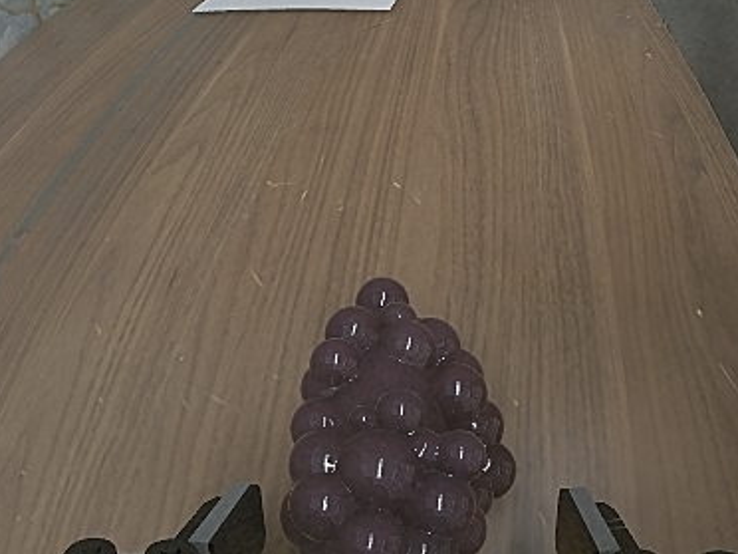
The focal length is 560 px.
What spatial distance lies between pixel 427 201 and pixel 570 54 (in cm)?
21.6

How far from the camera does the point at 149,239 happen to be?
30.5 cm

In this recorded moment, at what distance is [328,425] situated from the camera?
0.167 meters

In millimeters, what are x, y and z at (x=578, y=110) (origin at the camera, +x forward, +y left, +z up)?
(353, -143, 115)

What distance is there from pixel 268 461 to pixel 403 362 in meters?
0.076

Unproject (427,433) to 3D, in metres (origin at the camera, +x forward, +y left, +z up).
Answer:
(0.160, -0.017, -0.046)

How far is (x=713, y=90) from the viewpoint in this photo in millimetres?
989

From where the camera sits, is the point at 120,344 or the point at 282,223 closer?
the point at 120,344

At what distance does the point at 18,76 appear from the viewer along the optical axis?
491 mm

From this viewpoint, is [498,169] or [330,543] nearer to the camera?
[330,543]

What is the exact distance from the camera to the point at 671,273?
0.834ft

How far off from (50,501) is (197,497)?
72mm

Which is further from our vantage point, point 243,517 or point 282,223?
point 282,223

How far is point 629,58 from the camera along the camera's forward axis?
1.312 feet

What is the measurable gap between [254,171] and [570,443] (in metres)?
0.238

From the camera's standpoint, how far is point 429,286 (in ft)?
0.870

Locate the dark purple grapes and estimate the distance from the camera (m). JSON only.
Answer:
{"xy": [362, 429], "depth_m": 0.163}

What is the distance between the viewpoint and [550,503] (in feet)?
0.627
